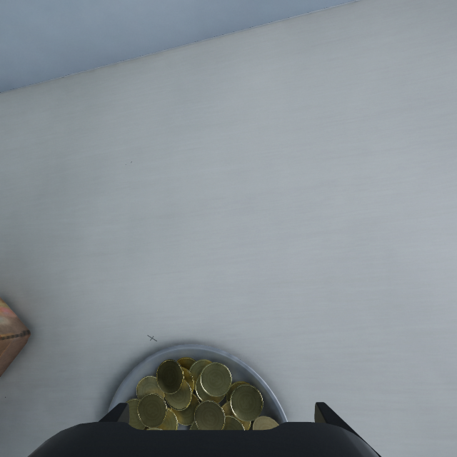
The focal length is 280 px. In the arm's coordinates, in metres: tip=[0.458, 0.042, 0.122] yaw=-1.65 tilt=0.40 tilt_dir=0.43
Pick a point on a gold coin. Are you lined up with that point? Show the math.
Gold coin: pixel (153, 385)
Going straight down, the gripper lands at: (258, 336)
Error right in the picture: about -0.116 m
Error up in the picture: about -0.054 m
Picture right, in the arm's axes = (cos(yaw), sin(yaw)) = (cos(-1.65), sin(-1.65)) = (-0.079, -0.997)
Picture up, in the arm's axes = (-sin(yaw), cos(yaw)) = (0.997, -0.079)
Move = error right * picture right + error up * picture up = -0.116 * (-0.079, -0.997) + (-0.054) * (0.997, -0.079) = (-0.045, 0.120) m
New position = tip + move = (0.458, 0.042) + (-0.045, 0.120) = (0.413, 0.162) m
Length of the move = sqrt((-0.045)^2 + 0.120^2) = 0.128 m
Lined up (within 0.02 m)? 0.128 >= 0.02, so no
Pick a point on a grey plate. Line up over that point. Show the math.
Grey plate: pixel (238, 365)
Going straight down, the gripper lands at: (258, 336)
Error right in the picture: about -0.019 m
Error up in the picture: about -0.026 m
Picture right, in the arm's axes = (cos(yaw), sin(yaw)) = (cos(-1.65), sin(-1.65)) = (-0.079, -0.997)
Picture up, in the arm's axes = (-sin(yaw), cos(yaw)) = (0.997, -0.079)
Move = error right * picture right + error up * picture up = -0.019 * (-0.079, -0.997) + (-0.026) * (0.997, -0.079) = (-0.024, 0.021) m
New position = tip + move = (0.458, 0.042) + (-0.024, 0.021) = (0.434, 0.063) m
Length of the move = sqrt((-0.024)^2 + 0.021^2) = 0.032 m
Already lined up (within 0.02 m)? 0.032 >= 0.02, so no
